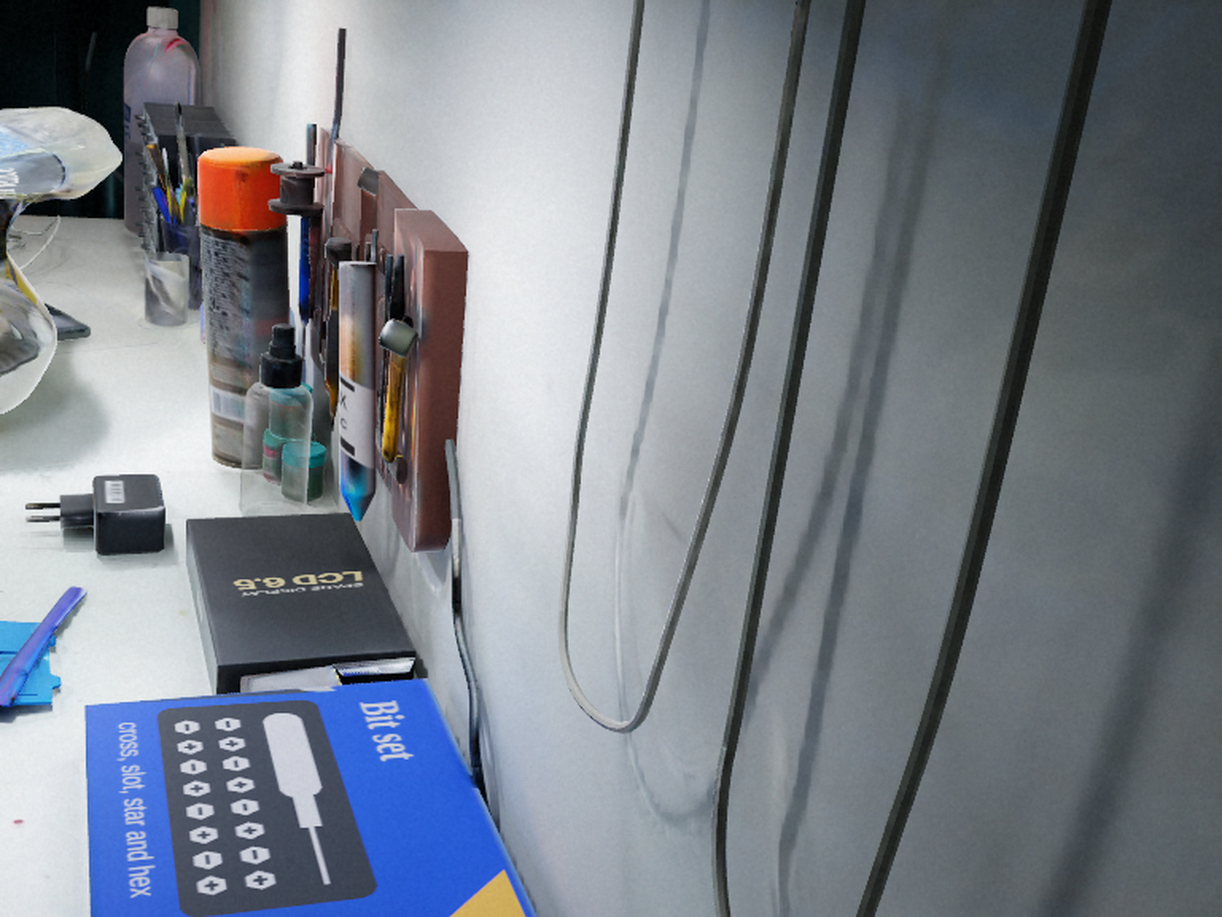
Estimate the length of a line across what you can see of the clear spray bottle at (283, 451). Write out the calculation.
Real size ≈ 4.0 cm
Opposite edges: (242, 448), (309, 453)
Size in pixels = √((309 − 242)² + (453 − 448)²) = 67 px
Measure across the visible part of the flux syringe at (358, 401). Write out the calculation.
Real size ≈ 13.2 cm
Opposite edges: (358, 261), (358, 520)
Size in pixels = 520 − 261 = 259 px
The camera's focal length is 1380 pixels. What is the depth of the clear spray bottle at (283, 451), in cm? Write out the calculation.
Distance from the camera = focal length × real size / size in pixels = 1380 × 4.0 / 67 = 82.4 cm
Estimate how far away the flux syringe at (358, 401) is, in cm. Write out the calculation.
Distance from the camera = focal length × real size / size in pixels = 1380 × 13.2 / 259 = 70.3 cm
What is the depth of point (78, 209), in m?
1.991
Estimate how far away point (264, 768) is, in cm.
56.4
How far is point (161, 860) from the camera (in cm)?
50.3
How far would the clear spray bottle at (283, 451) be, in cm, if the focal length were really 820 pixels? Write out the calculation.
Distance from the camera = focal length × real size / size in pixels = 820 × 4.0 / 67 = 49.0 cm
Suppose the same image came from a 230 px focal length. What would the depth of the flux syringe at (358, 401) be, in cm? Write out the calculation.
Distance from the camera = focal length × real size / size in pixels = 230 × 13.2 / 259 = 11.7 cm
